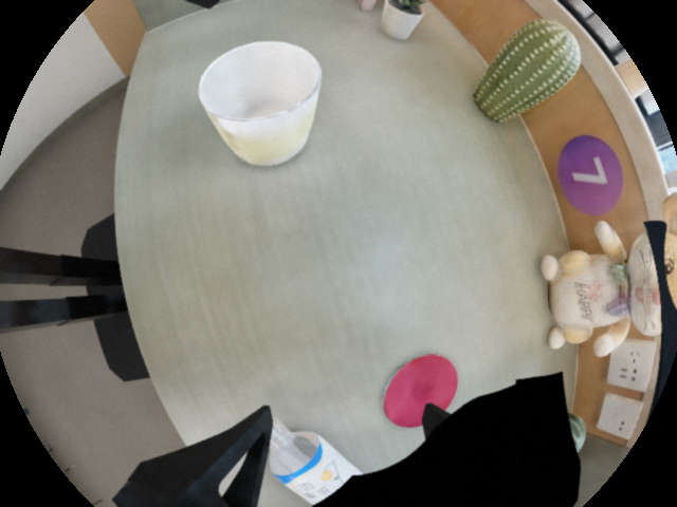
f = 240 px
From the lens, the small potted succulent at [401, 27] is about 23.9 cm away.
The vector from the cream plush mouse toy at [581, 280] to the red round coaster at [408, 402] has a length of 26.0 cm.
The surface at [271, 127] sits 14.7 cm from the camera.
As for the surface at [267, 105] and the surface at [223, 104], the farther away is the surface at [267, 105].
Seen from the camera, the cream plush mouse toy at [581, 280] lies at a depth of 19.3 cm.
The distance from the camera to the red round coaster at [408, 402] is 21.2 cm.
